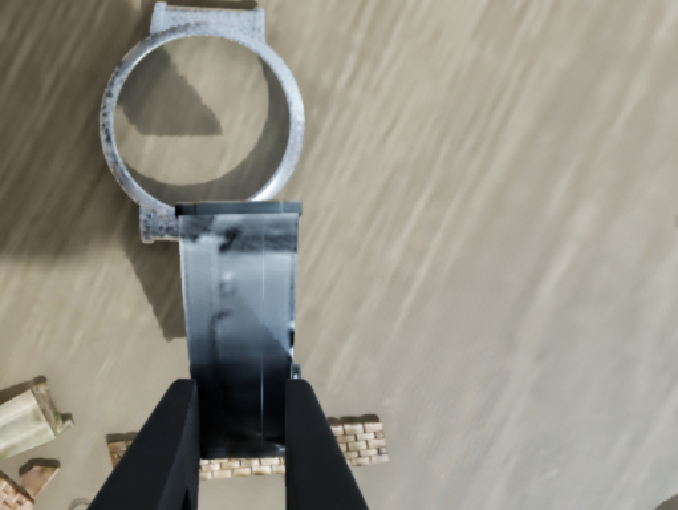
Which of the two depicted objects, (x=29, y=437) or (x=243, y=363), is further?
(x=29, y=437)

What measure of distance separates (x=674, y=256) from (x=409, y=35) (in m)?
0.084

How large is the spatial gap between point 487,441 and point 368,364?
0.035 m

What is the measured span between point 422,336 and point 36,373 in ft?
0.310

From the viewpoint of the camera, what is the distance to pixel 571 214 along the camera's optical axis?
0.634 ft

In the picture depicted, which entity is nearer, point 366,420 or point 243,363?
point 243,363

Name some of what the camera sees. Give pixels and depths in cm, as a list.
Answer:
- gold watch clasp (25, 429): 18.3 cm
- silver watch case (166, 141): 17.6 cm

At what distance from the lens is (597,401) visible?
7.73 inches

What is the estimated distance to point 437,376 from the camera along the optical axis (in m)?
0.193

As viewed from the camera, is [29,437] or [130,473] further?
[29,437]

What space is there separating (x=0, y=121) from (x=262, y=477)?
108 millimetres

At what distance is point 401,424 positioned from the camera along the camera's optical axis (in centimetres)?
19.3

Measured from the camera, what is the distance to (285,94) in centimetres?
17.7

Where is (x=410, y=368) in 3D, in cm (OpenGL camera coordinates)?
(1.7, -2.7, -19.3)

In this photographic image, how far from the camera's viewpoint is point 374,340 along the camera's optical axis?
19.1cm

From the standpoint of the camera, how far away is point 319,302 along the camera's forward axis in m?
0.190

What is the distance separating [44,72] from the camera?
0.182 m

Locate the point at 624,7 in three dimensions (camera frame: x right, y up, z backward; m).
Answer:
(0.069, 0.060, -0.191)
